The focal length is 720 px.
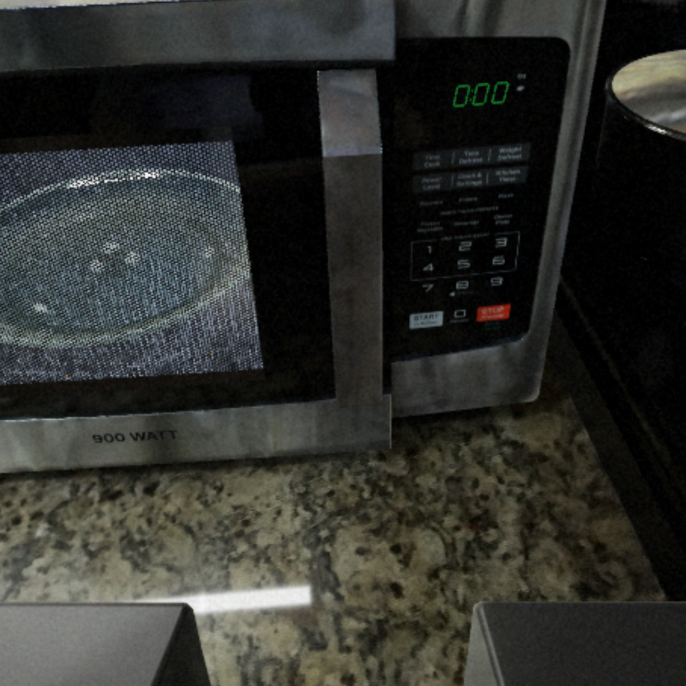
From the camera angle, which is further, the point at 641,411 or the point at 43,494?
the point at 43,494

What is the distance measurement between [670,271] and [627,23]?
252 mm

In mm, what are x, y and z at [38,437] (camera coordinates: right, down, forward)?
(-177, 55, 420)

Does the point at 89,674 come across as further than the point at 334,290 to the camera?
No

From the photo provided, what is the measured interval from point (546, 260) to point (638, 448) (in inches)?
4.95

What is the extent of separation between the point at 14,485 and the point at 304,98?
12.72 inches

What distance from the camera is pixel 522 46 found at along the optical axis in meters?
0.328

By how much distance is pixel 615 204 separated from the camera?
532mm

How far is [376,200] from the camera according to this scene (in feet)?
0.974

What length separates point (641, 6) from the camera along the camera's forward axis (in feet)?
2.046

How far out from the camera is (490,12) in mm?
315

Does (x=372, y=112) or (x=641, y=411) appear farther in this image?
(x=641, y=411)

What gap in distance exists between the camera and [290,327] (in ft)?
1.247

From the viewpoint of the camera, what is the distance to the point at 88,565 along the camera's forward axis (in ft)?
1.382

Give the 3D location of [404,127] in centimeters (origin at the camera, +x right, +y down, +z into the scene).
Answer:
(2.9, -10.3, 34.5)

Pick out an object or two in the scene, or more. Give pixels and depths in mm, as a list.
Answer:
- black pot (639,197): 507 mm

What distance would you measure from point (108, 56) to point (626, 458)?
13.82 inches

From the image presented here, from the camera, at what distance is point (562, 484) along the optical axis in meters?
0.452
